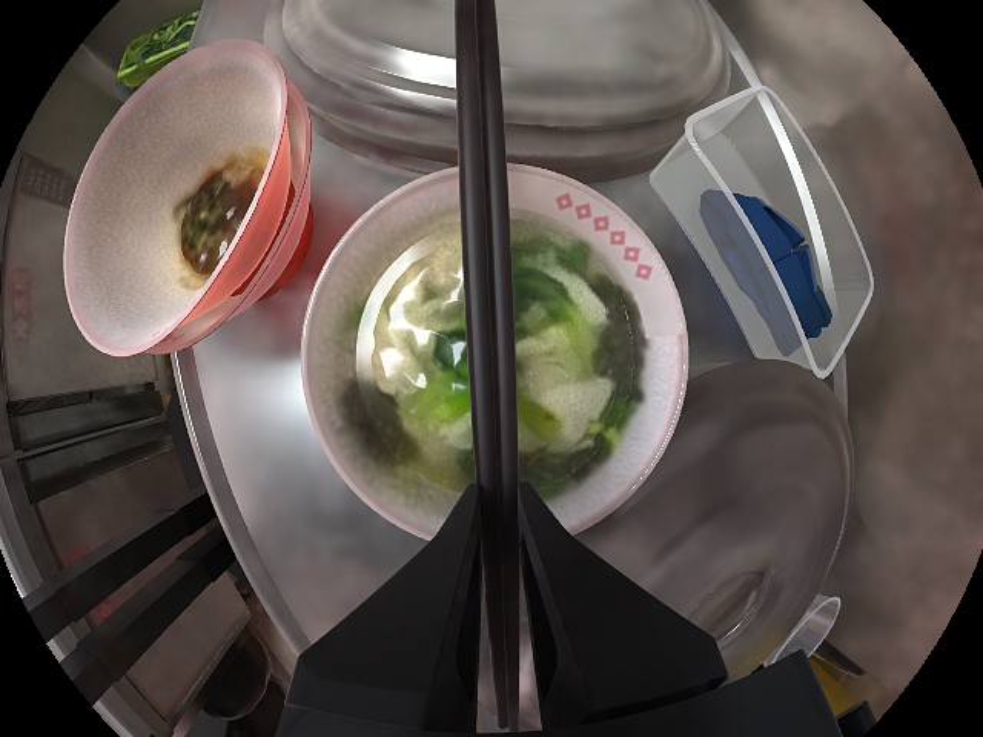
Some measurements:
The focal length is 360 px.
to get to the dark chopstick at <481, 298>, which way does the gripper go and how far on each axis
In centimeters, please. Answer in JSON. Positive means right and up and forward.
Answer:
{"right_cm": -0.5, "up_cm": 5.7, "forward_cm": 1.8}
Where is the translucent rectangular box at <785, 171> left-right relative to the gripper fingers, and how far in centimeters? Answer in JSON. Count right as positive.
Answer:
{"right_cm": 27.7}
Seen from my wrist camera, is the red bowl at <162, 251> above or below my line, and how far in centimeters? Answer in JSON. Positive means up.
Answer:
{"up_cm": 8.6}
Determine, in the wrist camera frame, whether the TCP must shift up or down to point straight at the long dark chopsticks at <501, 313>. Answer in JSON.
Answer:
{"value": "up"}
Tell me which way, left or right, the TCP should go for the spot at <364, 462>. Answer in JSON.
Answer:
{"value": "left"}
